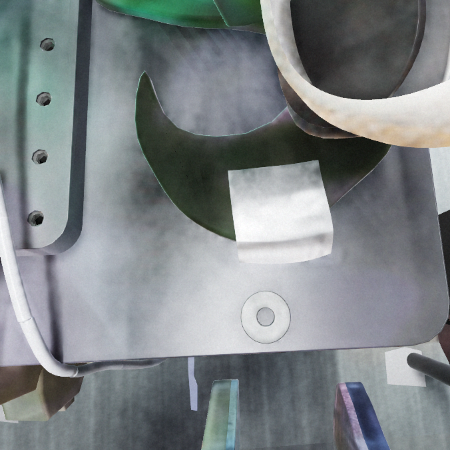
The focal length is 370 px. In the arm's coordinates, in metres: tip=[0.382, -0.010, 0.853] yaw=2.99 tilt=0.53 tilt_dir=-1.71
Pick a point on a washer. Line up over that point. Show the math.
Washer: pixel (265, 337)
Spot straight below the gripper: (260, 307)
Offset right in the picture ≈ -0.005 m
Offset up in the picture ≈ 0.014 m, after correcting for the viewing angle (in raw pixels, the point is below the landing spot)
Picture right, in the arm's axes = (cos(yaw), sin(yaw)) = (cos(2.99), sin(2.99)) = (-0.989, 0.151)
Picture up, in the arm's axes = (-sin(yaw), cos(yaw)) = (-0.151, -0.989)
Move = offset right × picture right + offset up × picture up = -0.005 × (-0.989, 0.151) + 0.014 × (-0.151, -0.989) = (0.003, -0.015) m
Goal = tip + move = (0.382, -0.010) + (0.003, -0.015) = (0.385, -0.025) m
Distance to move = √(0.003² + (-0.015)²) = 0.015 m
Lined up before the move (within 0.02 m)? 0.015 < 0.02, so yes
